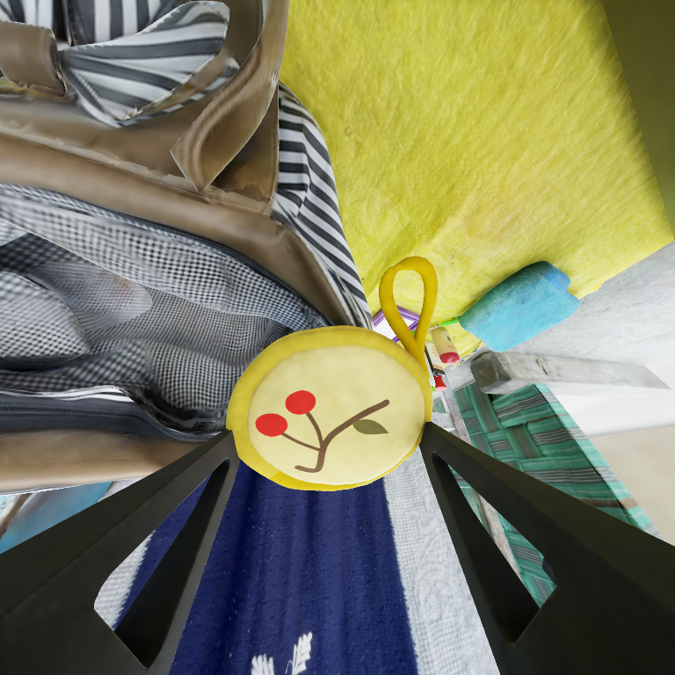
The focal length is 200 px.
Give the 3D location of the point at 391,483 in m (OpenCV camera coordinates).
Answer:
(0.105, 0.285, 0.392)

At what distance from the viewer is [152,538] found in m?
0.27

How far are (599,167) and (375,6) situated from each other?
25.3cm

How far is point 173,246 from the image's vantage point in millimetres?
97

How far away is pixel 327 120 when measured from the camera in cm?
16.7

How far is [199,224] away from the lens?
0.08m

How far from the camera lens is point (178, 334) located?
0.613 ft

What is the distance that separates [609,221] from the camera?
245mm

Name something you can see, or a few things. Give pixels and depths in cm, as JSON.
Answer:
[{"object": "round pouch", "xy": [301, 381], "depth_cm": 8.0}, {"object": "blue towel", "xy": [517, 319], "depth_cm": 33.3}, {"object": "grey wooden plank", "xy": [581, 376], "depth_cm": 48.9}]

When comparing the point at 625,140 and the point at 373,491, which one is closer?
the point at 625,140

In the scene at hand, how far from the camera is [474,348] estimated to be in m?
0.46

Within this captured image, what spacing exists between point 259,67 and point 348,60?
13.6 centimetres

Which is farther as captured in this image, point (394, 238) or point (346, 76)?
point (394, 238)

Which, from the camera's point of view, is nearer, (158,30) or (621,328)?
(158,30)

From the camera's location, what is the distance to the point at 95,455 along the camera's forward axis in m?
0.12

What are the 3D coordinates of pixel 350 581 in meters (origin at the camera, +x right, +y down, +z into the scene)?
(0.020, 0.374, 0.308)

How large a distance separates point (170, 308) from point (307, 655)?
0.45 meters

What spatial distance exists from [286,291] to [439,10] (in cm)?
21.0
